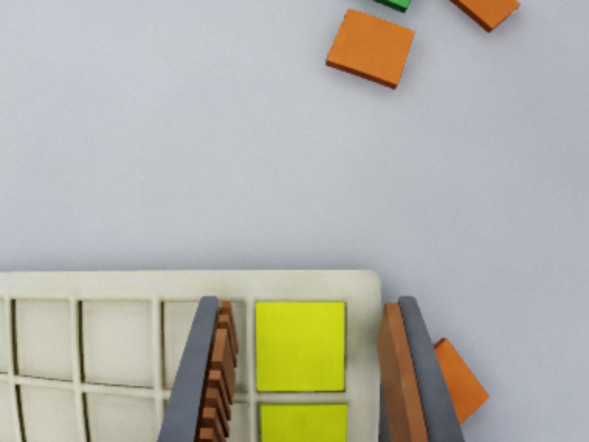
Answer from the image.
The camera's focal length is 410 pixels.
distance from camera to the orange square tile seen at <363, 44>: 12.9 centimetres
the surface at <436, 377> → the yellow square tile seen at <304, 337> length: 4.8 centimetres
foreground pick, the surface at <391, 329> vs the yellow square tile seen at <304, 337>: the surface at <391, 329>
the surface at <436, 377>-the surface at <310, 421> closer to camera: the surface at <436, 377>
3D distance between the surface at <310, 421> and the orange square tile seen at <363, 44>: 12.0 centimetres
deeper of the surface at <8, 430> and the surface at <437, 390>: the surface at <8, 430>
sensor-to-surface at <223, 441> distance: 6.8 centimetres
